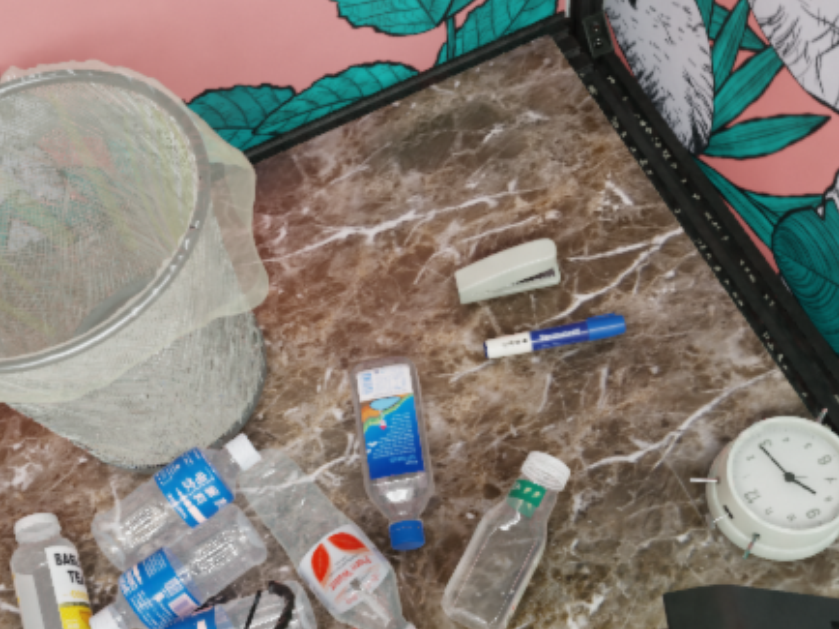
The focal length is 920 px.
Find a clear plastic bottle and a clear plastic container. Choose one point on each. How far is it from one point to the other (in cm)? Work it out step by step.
Clear plastic bottle: at (57, 620), depth ≈ 80.5 cm
Clear plastic container: at (497, 552), depth ≈ 77.5 cm
Gap across the image ≈ 38.6 cm
Depth gap = 80.5 - 77.5 = 3.0 cm
Distance = √(gap across the image² + depth gap²) = √(38.6² + 3.0²) = 38.7 cm
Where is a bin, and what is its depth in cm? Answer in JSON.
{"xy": [47, 415], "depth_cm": 74.2}
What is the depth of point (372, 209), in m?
0.990
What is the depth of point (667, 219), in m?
0.935
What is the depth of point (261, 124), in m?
1.049
